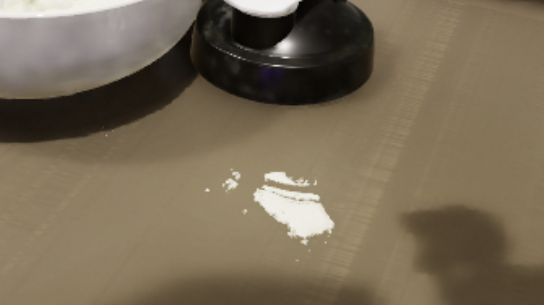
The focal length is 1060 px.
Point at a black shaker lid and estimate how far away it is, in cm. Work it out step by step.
Position in the image: (242, 39)
Edge pixels: (203, 4), (373, 58)
Size in the image = √((373 - 203)² + (58 - 4)²) = 178 px
Physical size ≈ 9.4 cm
Distance from the camera = focal length · physical size / size in the image = 1060 · 9.4 / 178 = 56.0 cm
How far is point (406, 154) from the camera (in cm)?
50.3
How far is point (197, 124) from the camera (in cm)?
50.2
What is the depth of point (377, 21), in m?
0.619
